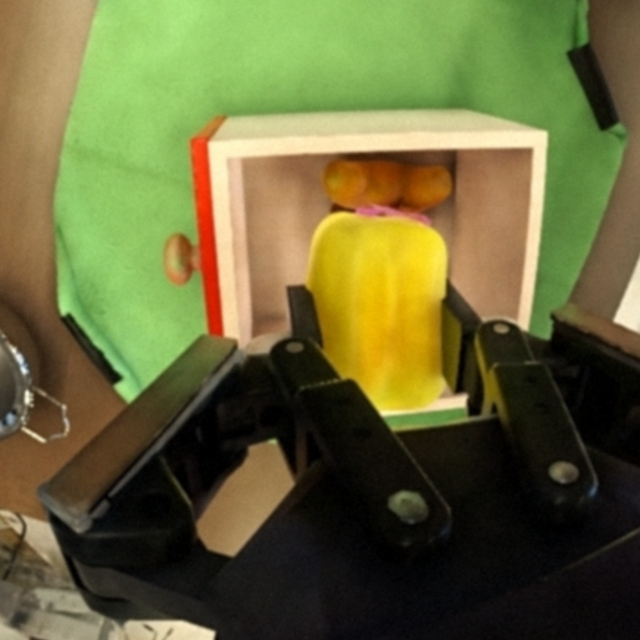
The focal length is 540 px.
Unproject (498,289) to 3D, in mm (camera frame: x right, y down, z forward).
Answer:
(77, -11, 227)

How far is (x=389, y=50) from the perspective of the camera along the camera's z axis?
0.24 meters

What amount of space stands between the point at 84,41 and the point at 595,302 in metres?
0.33

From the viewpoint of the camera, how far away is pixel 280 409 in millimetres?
125

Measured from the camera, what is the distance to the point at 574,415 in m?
0.13

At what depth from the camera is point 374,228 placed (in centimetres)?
14.5

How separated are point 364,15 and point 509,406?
0.21m

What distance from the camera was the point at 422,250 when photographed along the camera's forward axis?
0.472 feet

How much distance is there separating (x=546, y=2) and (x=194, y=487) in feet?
0.90

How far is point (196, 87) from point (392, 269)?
0.15 meters

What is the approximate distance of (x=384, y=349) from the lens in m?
0.15

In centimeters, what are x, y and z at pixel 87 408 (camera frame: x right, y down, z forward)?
(-14.2, 5.9, 31.6)

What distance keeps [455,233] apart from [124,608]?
0.789ft

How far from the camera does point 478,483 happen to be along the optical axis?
0.09 meters

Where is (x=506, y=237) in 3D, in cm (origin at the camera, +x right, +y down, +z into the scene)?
(7.7, -3.1, 21.3)

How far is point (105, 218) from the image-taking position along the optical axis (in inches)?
10.29

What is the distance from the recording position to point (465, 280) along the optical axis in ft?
0.88
